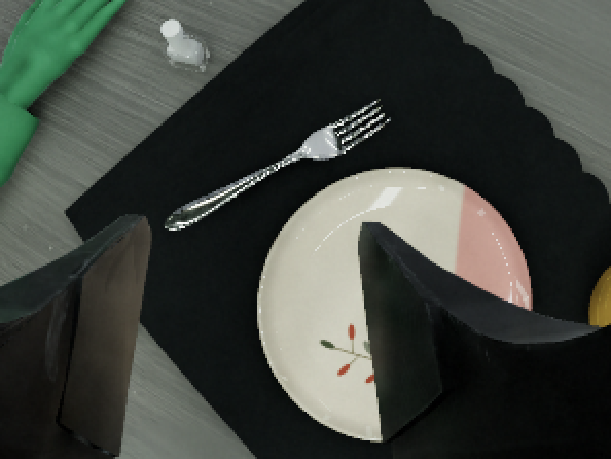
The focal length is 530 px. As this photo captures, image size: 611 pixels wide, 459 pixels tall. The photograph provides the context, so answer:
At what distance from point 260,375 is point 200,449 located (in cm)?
8.3

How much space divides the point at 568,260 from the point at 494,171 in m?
0.10

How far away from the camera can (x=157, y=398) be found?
16.22 inches

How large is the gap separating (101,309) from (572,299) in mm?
393

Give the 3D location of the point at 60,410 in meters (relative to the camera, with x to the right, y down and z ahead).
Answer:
(-0.042, 0.033, 0.082)

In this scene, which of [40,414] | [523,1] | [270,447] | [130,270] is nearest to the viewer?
[40,414]

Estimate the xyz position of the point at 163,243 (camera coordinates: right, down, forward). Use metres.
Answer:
(-0.115, 0.013, 0.421)

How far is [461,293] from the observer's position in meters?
0.09

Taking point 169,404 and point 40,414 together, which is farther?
point 169,404

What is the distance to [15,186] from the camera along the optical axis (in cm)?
43.9

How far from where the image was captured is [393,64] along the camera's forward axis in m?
0.42

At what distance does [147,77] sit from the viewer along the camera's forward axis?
442 mm

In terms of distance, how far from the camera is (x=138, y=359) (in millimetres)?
416

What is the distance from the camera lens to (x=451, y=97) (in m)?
0.42

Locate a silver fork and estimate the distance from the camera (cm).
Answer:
(319, 147), 41.4 cm

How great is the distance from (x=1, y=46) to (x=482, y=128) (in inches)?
18.61

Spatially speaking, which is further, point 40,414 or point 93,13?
point 93,13

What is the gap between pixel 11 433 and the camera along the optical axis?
65mm
